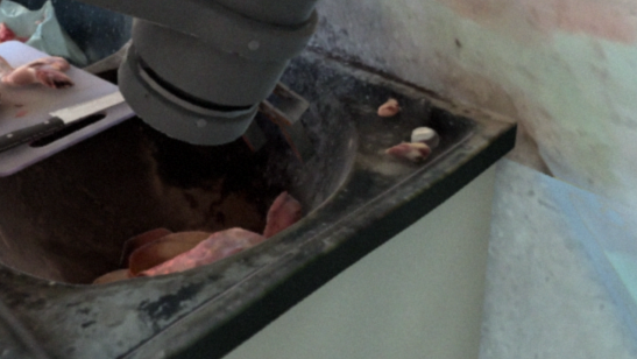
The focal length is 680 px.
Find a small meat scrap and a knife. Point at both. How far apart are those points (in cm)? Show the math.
Small meat scrap: at (411, 149), depth ≈ 70.0 cm
Knife: at (1, 146), depth ≈ 73.7 cm
Offset in the image plane ≈ 44.0 cm
Depth offset = 73.7 - 70.0 = 3.7 cm
Straight-line distance = sqrt(offset in the image plane^2 + depth offset^2) = sqrt(44.0^2 + 3.7^2) = 44.2 cm
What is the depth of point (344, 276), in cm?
61.3
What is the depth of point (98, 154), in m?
0.927
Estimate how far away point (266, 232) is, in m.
0.840
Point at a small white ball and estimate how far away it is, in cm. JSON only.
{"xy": [429, 136], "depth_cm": 72.2}
